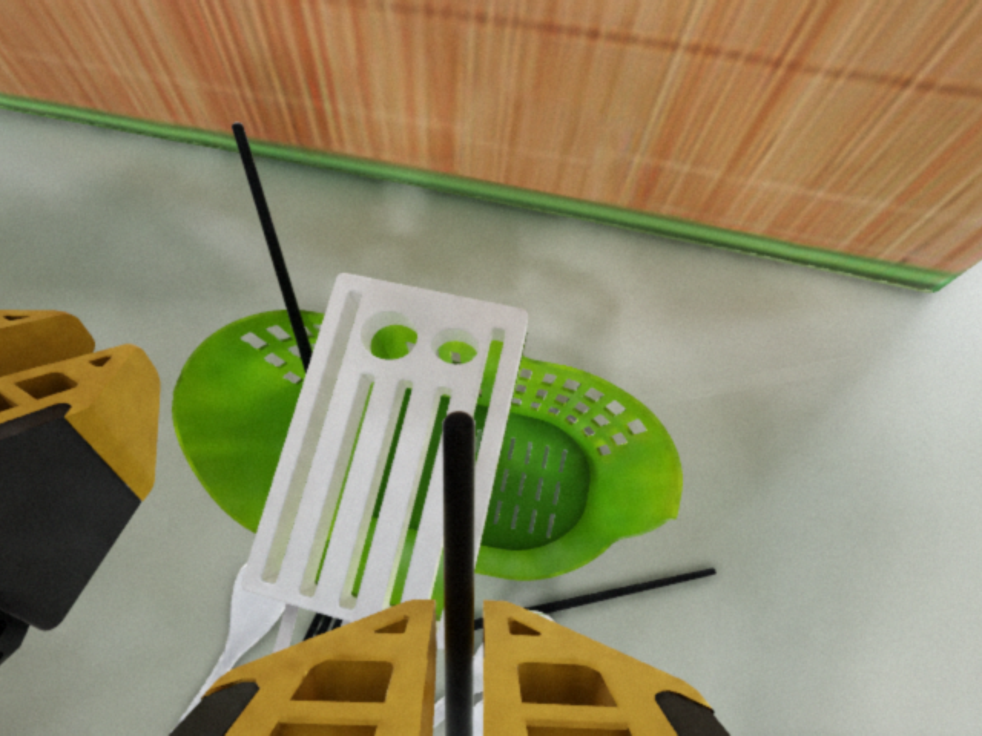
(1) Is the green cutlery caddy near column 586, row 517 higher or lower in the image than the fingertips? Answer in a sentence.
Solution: In the image, the green cutlery caddy near column 586, row 517 appears higher than the fingertips.
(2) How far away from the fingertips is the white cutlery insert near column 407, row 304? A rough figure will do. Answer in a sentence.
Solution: Measured at the fingertips, my distance to the white cutlery insert near column 407, row 304 is 5 inches.
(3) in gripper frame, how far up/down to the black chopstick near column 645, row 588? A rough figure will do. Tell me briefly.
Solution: You'd move 7 inches down.
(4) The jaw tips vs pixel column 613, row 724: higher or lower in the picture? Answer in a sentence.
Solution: The jaw tips are higher in the picture.
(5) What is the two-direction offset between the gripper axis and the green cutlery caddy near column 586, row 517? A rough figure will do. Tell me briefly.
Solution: It's 3 inches to the right and 5 inches down.
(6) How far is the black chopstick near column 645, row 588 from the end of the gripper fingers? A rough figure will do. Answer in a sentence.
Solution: The gap from the gripper tips to the black chopstick near column 645, row 588 is around 11 inches.
